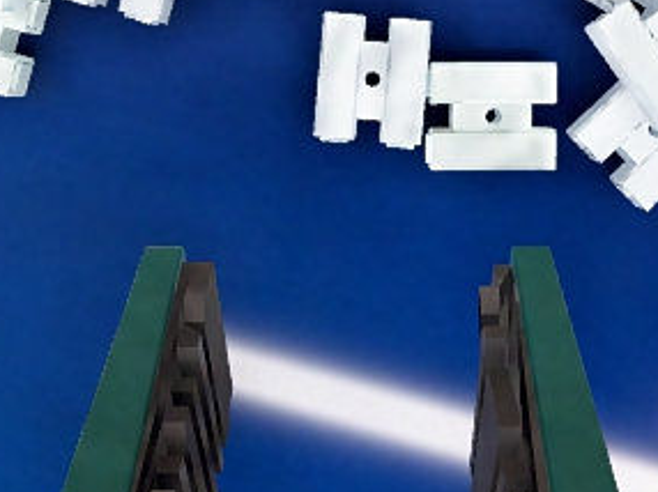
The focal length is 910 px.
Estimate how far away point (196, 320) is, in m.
0.09
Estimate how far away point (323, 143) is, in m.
0.16
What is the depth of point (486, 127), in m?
0.15
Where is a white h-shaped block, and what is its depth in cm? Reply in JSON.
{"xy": [445, 150], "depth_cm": 14.8}
